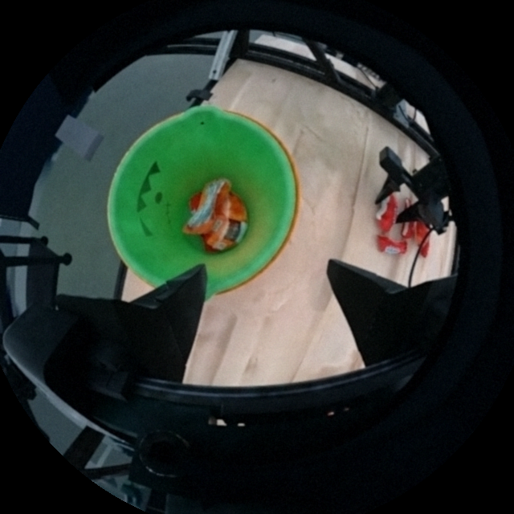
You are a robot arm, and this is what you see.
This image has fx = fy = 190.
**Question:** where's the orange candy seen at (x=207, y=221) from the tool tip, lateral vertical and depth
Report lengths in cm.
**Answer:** 5.9 centimeters left, then 0.0 centimeters up, then 12.1 centimeters forward

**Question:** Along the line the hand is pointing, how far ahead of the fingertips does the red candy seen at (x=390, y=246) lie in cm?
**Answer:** 15.7 centimeters

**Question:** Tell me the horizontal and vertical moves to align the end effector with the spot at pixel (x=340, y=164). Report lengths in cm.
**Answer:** 15.9 centimeters right, then 8.3 centimeters up

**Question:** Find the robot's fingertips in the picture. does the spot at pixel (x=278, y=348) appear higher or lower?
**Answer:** lower

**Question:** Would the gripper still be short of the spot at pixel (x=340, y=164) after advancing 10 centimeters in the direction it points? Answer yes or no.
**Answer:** yes

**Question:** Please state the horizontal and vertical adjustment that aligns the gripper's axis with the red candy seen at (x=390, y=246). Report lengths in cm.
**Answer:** 24.5 centimeters right, then 5.0 centimeters down

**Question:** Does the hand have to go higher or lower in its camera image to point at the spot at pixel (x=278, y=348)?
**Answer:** down

